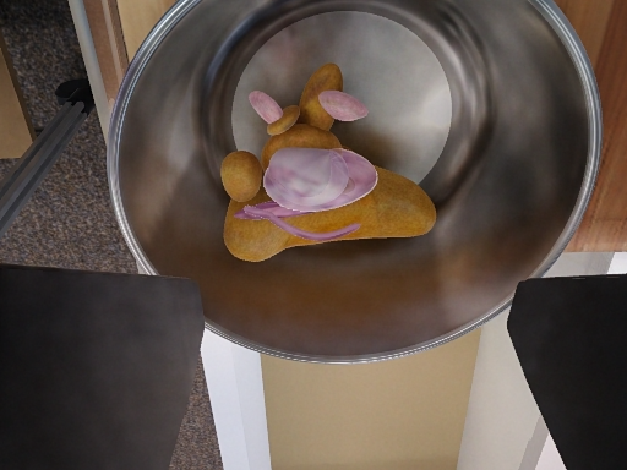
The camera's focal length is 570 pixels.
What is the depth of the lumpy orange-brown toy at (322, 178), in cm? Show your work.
Real span: about 4.1 cm
Endpoints: (307, 83), (332, 240)
Span in the image = sqrt((332 - 307)^2 + (240 - 83)^2) = 159 px
Depth = focal length * real span / span in the image = 570 * 4.1 / 159 = 14.7 cm
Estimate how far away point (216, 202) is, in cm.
17.9
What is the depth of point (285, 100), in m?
0.169
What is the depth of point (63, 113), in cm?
61.5
